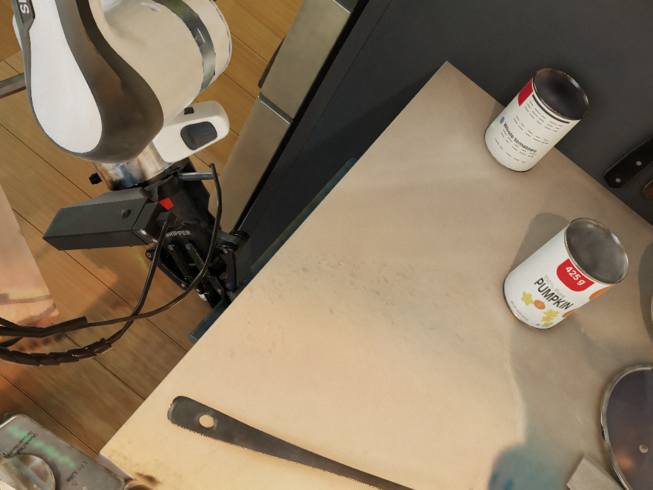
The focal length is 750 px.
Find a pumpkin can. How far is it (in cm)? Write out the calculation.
Position in the image: (578, 266)
Edge pixels: (509, 309), (617, 237)
Size in the image = sqrt((617 - 509)^2 + (309 - 237)^2) = 130 px
Physical size: about 13.3 cm
Distance = focal length * physical size / size in the image = 750 * 13.3 / 130 = 76.7 cm
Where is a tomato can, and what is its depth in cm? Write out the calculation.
Position in the image: (562, 108)
Edge pixels: (494, 160), (574, 80)
Size in the image = sqrt((574 - 494)^2 + (160 - 80)^2) = 113 px
Physical size: about 13.1 cm
Distance = focal length * physical size / size in the image = 750 * 13.1 / 113 = 86.9 cm
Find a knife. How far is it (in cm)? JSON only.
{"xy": [639, 157], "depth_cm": 91.6}
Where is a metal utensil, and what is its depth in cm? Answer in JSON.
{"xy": [238, 436], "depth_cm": 62.5}
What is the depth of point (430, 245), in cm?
82.1
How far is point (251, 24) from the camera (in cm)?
221.9
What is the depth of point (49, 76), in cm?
52.0
